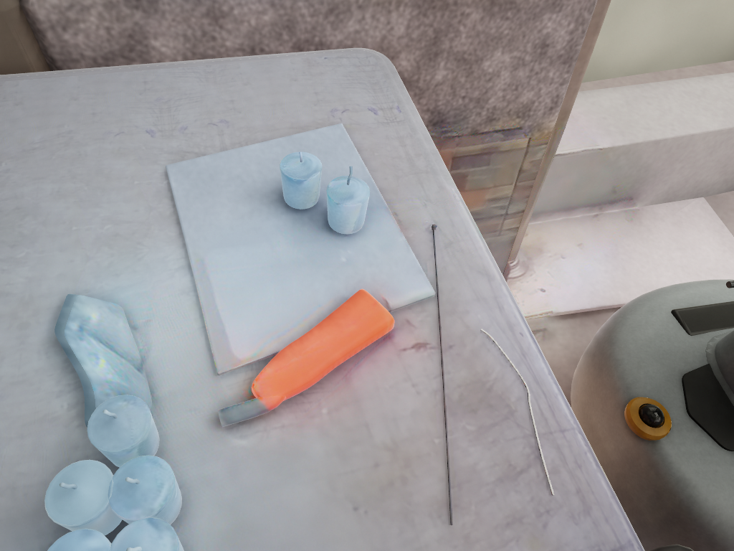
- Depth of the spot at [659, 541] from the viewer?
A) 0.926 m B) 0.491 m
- A)
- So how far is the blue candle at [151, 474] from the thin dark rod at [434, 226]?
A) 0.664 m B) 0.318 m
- B)
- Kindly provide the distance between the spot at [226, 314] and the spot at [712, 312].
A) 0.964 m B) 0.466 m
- A)
